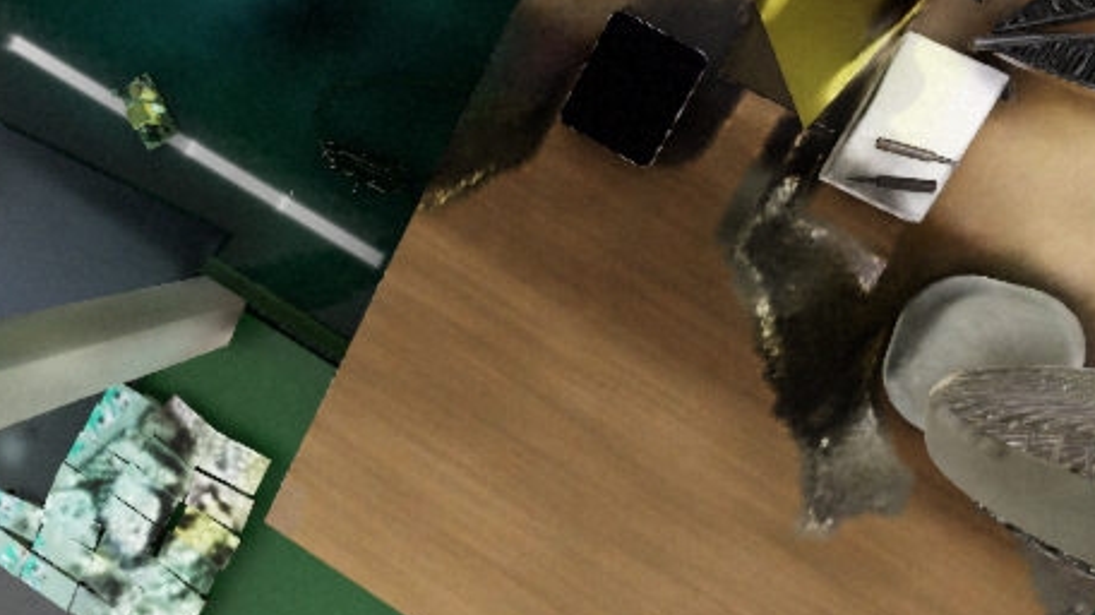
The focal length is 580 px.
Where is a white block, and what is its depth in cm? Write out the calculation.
Location: (944, 90)
Endpoints: (864, 97), (962, 155)
Apparent size = sqrt((962 - 864)**2 + (155 - 97)**2) = 114 px
Physical size ~ 5.8 cm
Distance = focal length * physical size / apparent size = 580 * 5.8 / 114 = 29.5 cm
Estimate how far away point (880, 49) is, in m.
0.32
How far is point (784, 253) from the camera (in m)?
0.34
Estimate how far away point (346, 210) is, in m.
0.49
